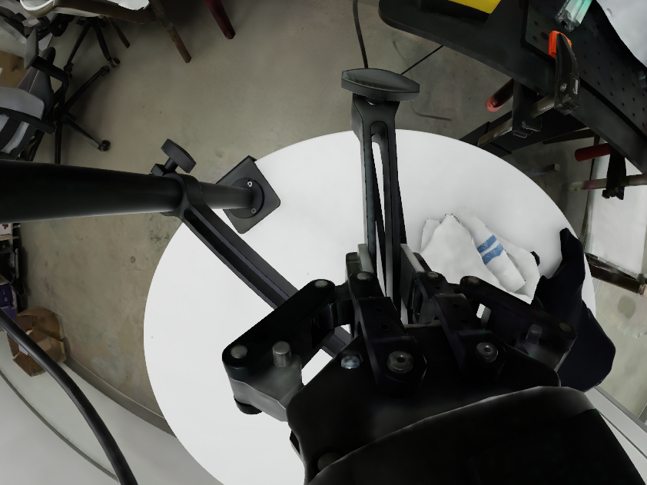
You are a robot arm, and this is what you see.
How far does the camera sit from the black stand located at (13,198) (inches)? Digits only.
2.7
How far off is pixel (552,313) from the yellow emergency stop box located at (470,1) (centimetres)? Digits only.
39.9
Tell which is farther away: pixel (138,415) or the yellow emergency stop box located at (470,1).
pixel (138,415)
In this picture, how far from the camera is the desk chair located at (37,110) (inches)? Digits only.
28.0
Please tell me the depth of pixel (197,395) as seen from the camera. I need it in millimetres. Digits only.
459
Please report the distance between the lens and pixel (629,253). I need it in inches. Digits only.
24.1
